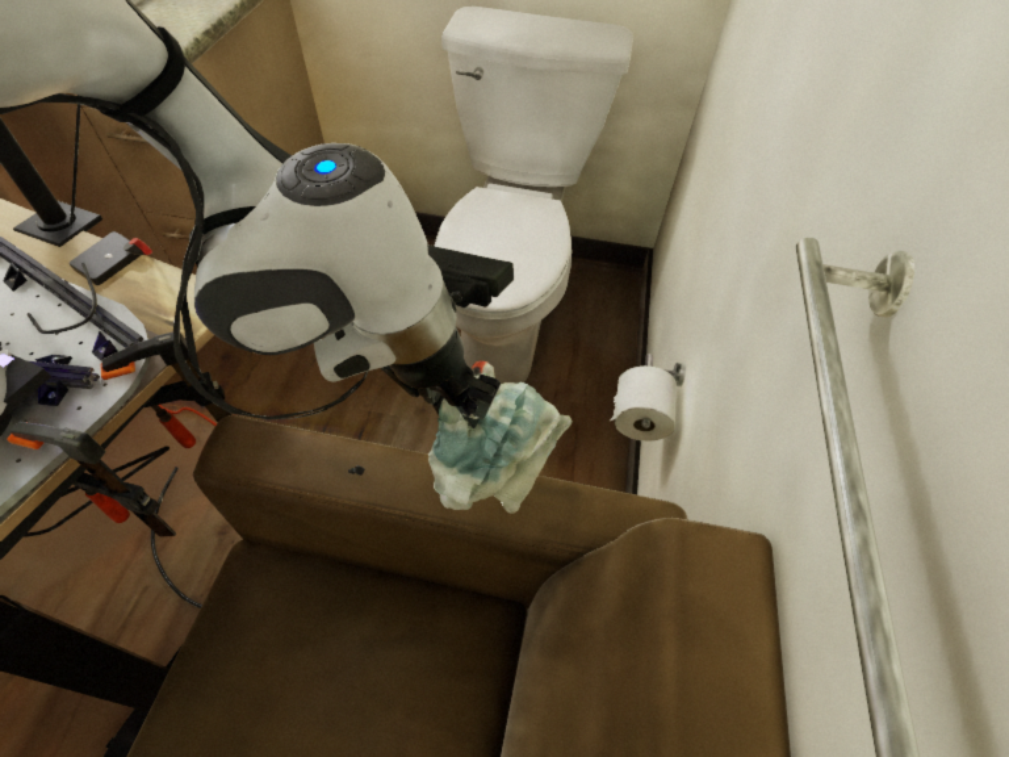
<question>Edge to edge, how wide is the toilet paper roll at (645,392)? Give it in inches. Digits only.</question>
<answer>4.4</answer>
